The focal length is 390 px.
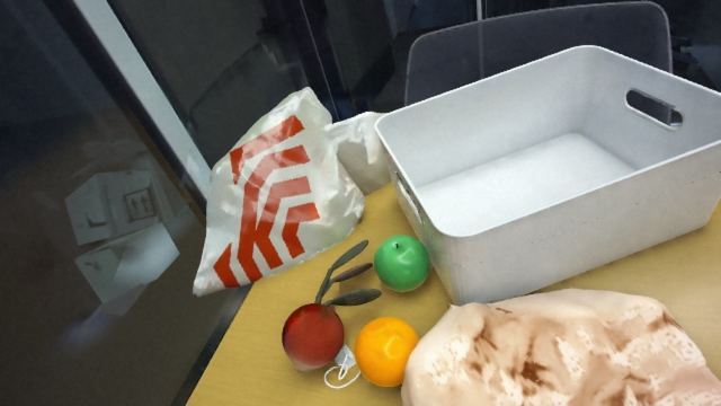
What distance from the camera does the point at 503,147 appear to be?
0.700m

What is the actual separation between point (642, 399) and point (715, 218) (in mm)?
310

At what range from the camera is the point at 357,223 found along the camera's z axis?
68.5 centimetres

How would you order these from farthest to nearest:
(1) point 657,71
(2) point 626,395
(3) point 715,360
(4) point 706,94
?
(1) point 657,71 > (4) point 706,94 > (3) point 715,360 > (2) point 626,395

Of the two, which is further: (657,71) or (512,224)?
(657,71)

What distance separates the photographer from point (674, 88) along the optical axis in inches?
19.92

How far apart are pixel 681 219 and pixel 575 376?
26.4 cm

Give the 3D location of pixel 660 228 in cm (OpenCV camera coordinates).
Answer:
(37.6, 3.2, 48.5)

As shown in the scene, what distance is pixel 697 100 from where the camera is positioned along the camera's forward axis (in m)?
0.481

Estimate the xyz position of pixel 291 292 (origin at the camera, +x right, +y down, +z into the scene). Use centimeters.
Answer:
(-10.8, 14.0, 60.5)

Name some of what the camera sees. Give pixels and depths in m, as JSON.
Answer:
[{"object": "red vegetable", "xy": [305, 336], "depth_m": 0.457}, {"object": "orange fruit", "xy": [380, 341], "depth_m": 0.433}, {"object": "white plastic bin", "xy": [504, 160], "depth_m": 0.710}, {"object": "green round fruit", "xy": [391, 262], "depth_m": 0.509}]

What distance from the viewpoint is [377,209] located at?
2.298 ft

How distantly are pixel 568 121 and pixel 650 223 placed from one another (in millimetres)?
290

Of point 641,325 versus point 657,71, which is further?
point 657,71

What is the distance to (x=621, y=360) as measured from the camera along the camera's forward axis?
1.262 feet

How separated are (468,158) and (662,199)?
0.305 meters

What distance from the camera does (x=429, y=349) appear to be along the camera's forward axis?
1.366ft

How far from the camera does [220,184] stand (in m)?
0.624
